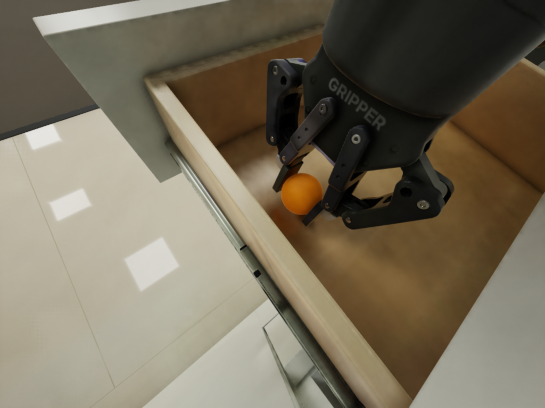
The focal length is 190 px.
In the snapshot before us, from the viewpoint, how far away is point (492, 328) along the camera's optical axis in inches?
2.37

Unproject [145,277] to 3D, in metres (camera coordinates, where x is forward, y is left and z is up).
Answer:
(0.785, 0.515, -0.295)

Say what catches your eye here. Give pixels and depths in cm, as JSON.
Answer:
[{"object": "orange ball", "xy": [299, 193], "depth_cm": 16.8}]

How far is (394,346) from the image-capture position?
17.5cm

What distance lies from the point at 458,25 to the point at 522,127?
0.350 metres

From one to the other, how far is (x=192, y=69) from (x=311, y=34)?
0.128m

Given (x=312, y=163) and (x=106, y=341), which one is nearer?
(x=312, y=163)

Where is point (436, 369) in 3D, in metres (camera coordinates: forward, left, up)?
(0.061, -0.052, -0.052)

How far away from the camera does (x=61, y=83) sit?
1123 mm

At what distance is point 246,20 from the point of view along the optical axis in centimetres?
15.8

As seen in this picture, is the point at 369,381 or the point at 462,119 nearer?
the point at 369,381

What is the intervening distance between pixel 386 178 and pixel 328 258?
135mm

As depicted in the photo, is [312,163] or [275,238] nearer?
[275,238]

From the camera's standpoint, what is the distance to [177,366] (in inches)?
27.04

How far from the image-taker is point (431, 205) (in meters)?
0.095

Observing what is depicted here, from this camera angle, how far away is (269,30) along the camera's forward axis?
17.6 cm

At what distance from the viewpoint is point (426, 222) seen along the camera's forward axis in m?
0.232

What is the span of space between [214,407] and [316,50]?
41.5 cm
